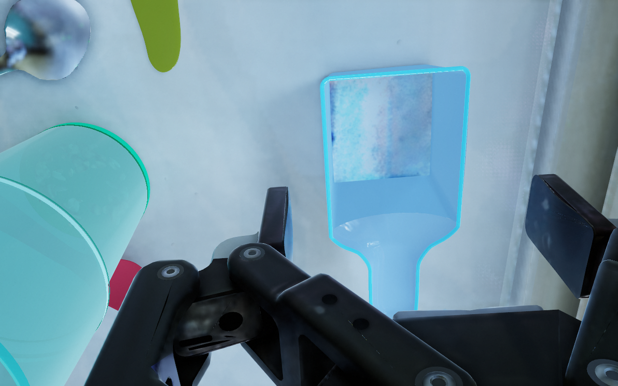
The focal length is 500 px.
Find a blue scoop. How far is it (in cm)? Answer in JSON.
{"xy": [392, 162], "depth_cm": 25.1}
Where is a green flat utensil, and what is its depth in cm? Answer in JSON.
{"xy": [167, 28], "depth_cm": 22.5}
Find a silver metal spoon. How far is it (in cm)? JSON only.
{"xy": [37, 40], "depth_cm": 23.3}
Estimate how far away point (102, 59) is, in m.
0.237
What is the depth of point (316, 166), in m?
0.258
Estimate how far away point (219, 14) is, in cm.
22.6
